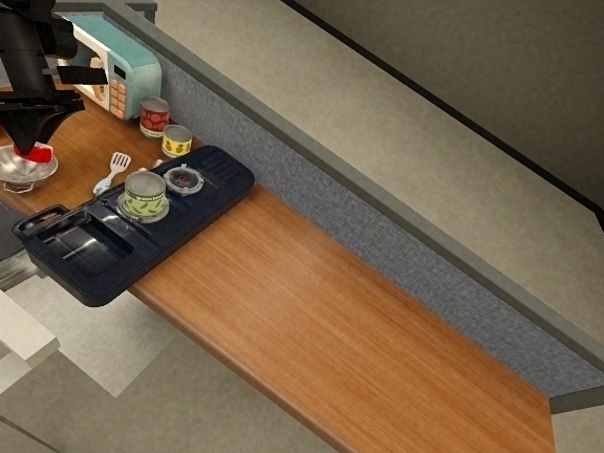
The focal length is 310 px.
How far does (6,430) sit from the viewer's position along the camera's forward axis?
480mm

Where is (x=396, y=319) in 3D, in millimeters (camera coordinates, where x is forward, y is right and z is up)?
(698, 217, -213)

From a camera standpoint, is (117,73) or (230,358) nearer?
(230,358)

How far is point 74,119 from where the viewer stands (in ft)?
2.27

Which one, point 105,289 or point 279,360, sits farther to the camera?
point 279,360

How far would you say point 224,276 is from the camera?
0.59m

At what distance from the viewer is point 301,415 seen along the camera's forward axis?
0.49 m

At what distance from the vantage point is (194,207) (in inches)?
24.15

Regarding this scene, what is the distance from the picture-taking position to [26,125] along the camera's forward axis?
510mm

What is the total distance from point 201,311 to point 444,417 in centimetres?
50.5

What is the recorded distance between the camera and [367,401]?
552 millimetres

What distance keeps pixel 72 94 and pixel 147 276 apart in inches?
13.26

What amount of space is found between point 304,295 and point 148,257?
1.006 feet

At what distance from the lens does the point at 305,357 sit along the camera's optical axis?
55.7cm

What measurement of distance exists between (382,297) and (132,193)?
0.56m

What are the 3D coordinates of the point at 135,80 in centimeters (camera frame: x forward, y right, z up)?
(67.0, -36.5, 32.0)

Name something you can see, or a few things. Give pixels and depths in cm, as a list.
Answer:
- silver metal colander (12, 171): 55.0 cm
- white slotted spatula (113, 170): 64.3 cm
- red tomato soup can (149, 120): 71.0 cm
- dark blue toy stove (68, 251): 49.5 cm
